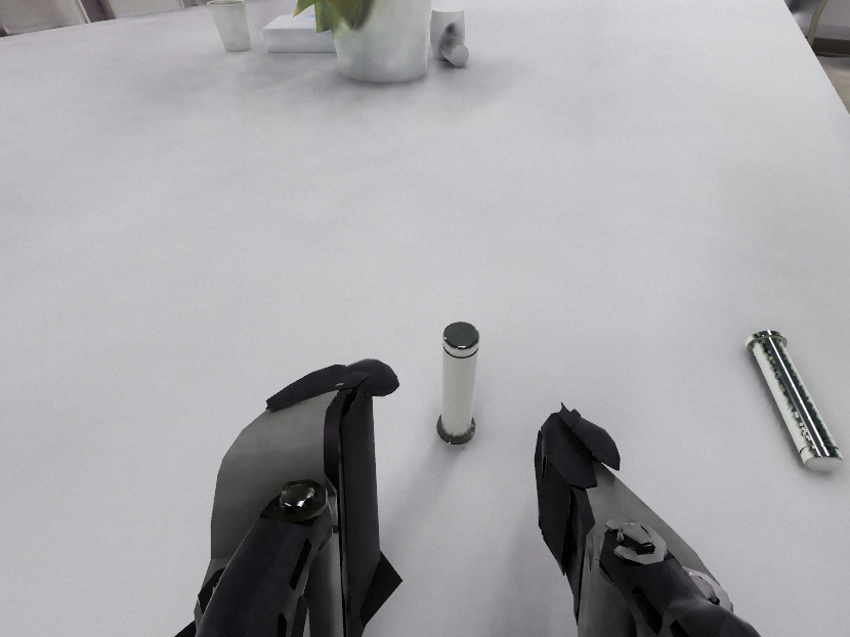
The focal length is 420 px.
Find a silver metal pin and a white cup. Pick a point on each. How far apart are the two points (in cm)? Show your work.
Silver metal pin: at (464, 365), depth ≈ 13.4 cm
White cup: at (229, 26), depth ≈ 61.4 cm
Difference across the image ≈ 50.0 cm
Depth difference = 61.4 − 13.4 = 48.0 cm
Distance = √(difference across the image² + depth difference²) = √(50.0² + 48.0²) = 69.3 cm
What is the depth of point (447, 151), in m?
0.374
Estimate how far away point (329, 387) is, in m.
0.084
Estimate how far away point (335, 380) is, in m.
0.088
